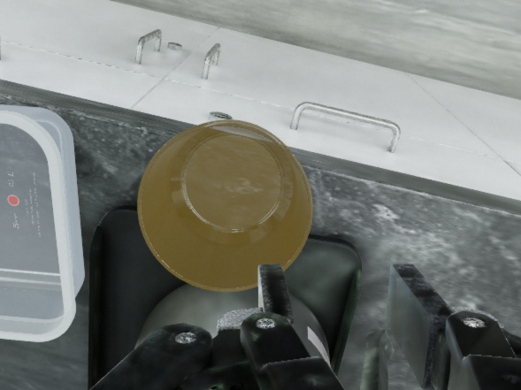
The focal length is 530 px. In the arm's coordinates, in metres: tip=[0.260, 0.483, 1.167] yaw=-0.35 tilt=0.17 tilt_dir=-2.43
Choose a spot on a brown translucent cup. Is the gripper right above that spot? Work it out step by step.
Brown translucent cup: at (210, 194)
Where the gripper would land: (293, 13)
Error right in the picture: about -0.071 m
Error up in the picture: about -0.065 m
Picture right, in the arm's axes = (cos(yaw), sin(yaw)) = (cos(-0.35), sin(-0.35)) = (0.939, -0.343)
Picture up, in the arm's axes = (-sin(yaw), cos(yaw)) = (0.343, 0.939)
Move = error right * picture right + error up * picture up = -0.071 * (0.939, -0.343) + (-0.065) * (0.343, 0.939) = (-0.089, -0.037) m
New position = tip + move = (0.260, 0.483) + (-0.089, -0.037) = (0.171, 0.446) m
Distance to move = sqrt((-0.089)^2 + (-0.037)^2) = 0.096 m
Lined up (within 0.02 m)? 0.096 >= 0.02, so no
